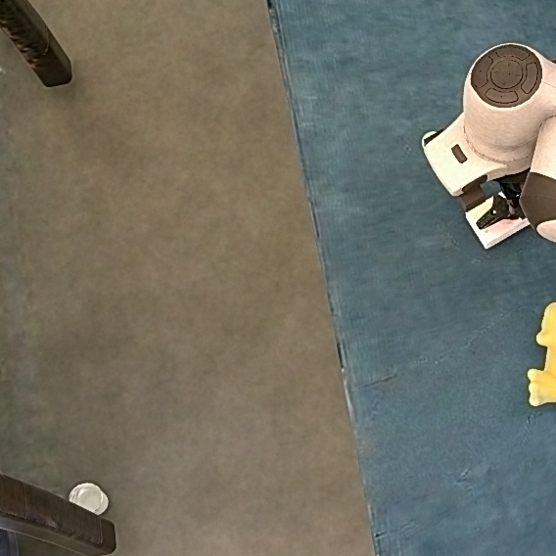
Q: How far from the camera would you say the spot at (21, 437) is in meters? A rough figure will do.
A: Approximately 2.7 m.
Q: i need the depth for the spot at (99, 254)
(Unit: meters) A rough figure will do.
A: Approximately 2.8 m.
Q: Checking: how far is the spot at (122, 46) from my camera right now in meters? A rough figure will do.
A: Approximately 2.9 m.
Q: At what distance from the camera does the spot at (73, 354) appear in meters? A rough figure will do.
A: Approximately 2.7 m.
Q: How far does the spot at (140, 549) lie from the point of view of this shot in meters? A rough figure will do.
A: Approximately 2.6 m.
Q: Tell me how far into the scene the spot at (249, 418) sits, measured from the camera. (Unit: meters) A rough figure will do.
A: Approximately 2.6 m.
